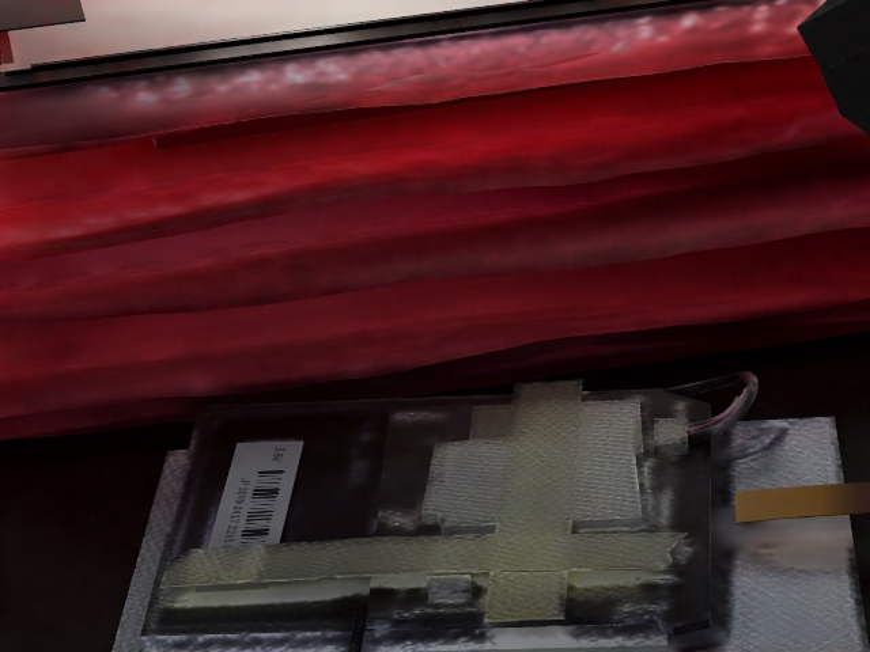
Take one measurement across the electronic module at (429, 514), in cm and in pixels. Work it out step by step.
Actual size ~ 11.1 cm
Edges: (170, 521), (710, 508)
Apparent size = sqrt((710 - 170)**2 + (521 - 508)**2) = 540 px
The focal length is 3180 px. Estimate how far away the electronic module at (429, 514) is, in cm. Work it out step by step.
Depth = focal length * actual size / apparent size = 3180 * 11.1 / 540 = 65.4 cm
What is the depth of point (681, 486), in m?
0.651
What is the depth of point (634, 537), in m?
0.629
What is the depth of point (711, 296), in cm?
72.9
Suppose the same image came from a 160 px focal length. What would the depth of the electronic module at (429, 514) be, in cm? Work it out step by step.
Depth = focal length * actual size / apparent size = 160 * 11.1 / 540 = 3.3 cm
